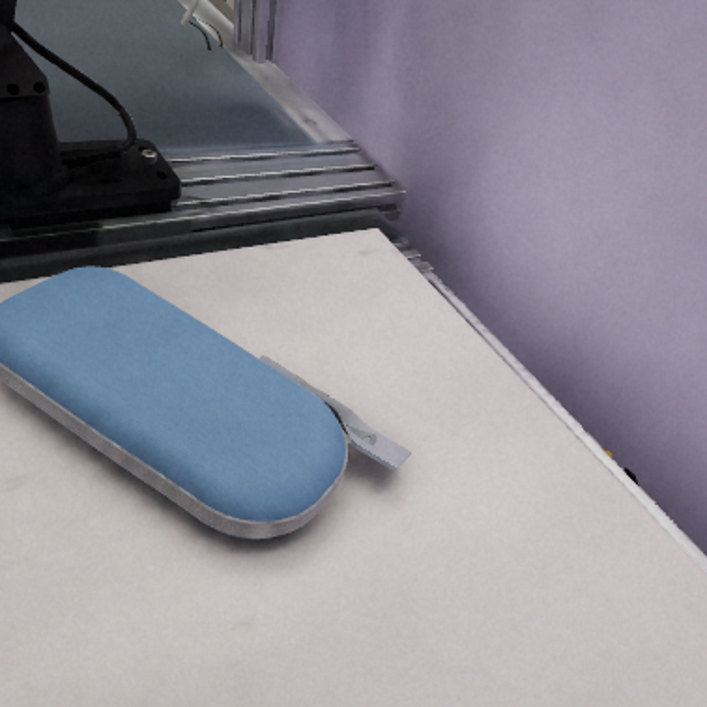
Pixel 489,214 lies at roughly 44.7 centimetres from the camera.
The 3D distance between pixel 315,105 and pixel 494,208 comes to 26.5 centimetres.
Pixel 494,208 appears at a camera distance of 44.1 centimetres.
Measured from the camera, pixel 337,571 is 25.5 centimetres away.
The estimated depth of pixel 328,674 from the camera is 22.3 centimetres.
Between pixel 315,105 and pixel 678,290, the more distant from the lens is pixel 315,105.
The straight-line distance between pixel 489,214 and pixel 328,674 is 35.0 centimetres.
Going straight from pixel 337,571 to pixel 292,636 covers 3.5 centimetres.
